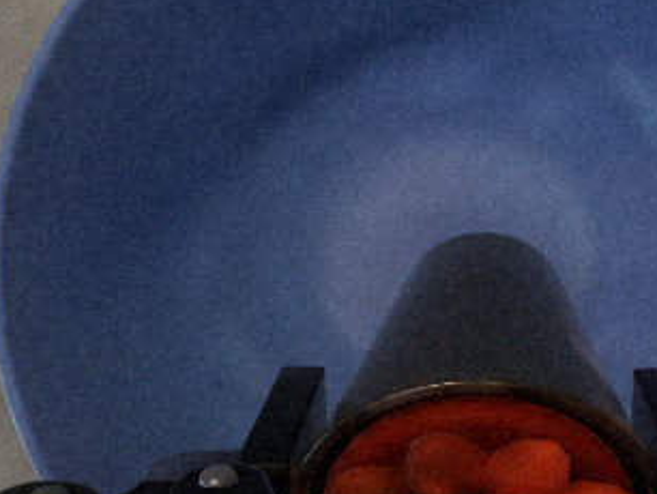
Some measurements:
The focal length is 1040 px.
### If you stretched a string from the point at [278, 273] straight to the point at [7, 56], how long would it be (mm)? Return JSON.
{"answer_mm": 80}

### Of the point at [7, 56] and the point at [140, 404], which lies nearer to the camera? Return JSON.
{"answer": "point at [140, 404]"}

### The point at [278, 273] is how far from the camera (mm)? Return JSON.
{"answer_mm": 233}

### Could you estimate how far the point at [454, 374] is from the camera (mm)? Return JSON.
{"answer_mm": 134}

